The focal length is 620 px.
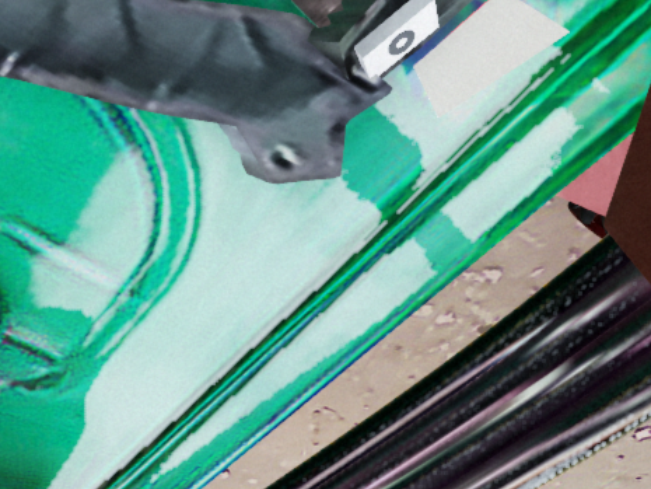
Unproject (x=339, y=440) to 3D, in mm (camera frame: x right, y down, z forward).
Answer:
(5, 84, 280)

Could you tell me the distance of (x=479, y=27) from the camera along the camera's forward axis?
158mm

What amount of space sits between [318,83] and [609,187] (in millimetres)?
787

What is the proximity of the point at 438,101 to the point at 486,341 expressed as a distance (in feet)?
0.383

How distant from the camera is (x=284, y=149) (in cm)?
15.0

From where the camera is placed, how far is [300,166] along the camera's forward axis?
5.97 inches

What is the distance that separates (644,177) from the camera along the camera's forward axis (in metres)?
0.075

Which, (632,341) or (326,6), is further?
(632,341)

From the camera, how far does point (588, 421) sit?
217 millimetres

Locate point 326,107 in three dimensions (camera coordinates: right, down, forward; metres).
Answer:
(0.000, -0.033, 0.149)

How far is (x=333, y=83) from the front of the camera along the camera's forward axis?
0.148 meters

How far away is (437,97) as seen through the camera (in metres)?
0.168

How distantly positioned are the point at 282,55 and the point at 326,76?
1.2 centimetres

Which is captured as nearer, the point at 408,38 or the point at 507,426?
the point at 408,38

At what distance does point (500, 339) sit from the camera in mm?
248

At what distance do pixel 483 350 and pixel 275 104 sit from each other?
147 millimetres

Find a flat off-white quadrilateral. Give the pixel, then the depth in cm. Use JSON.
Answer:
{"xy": [511, 32], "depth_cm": 16.0}

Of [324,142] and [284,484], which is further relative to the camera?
[284,484]
